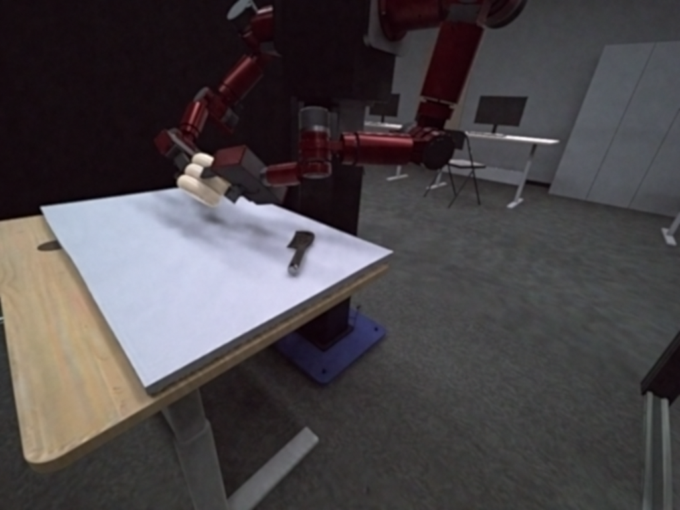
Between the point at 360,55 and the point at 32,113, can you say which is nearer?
the point at 360,55

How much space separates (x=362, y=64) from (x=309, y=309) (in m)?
0.637

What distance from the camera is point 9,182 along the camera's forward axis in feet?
3.946

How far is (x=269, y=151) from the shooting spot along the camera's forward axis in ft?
6.765

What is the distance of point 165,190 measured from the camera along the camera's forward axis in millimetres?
981

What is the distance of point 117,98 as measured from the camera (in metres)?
1.381

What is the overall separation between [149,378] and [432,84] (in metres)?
0.678

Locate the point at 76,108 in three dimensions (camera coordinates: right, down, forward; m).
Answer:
(-1.186, -0.658, 1.309)

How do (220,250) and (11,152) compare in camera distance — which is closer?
(220,250)

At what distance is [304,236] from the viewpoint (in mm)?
696

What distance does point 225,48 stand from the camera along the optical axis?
166.6cm

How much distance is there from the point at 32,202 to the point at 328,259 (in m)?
1.487

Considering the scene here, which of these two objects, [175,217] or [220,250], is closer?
[220,250]

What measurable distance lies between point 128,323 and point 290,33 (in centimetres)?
84.9

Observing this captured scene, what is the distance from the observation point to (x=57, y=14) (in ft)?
3.883

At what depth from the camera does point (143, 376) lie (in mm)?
330

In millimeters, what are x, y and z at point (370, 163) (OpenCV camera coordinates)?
(61, -184, 585)
